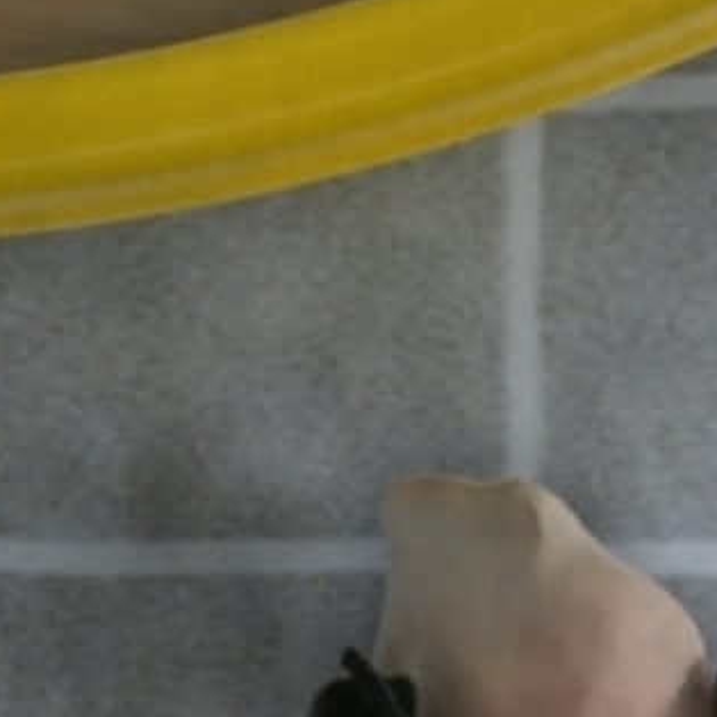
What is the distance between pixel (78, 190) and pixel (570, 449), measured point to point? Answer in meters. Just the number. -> 0.073
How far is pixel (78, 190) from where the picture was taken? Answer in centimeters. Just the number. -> 6.2
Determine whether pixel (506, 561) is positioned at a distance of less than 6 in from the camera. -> Yes.
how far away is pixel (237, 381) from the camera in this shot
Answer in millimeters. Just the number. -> 126
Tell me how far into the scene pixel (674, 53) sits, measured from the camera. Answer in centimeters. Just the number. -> 6.4
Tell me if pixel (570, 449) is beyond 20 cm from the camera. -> No.
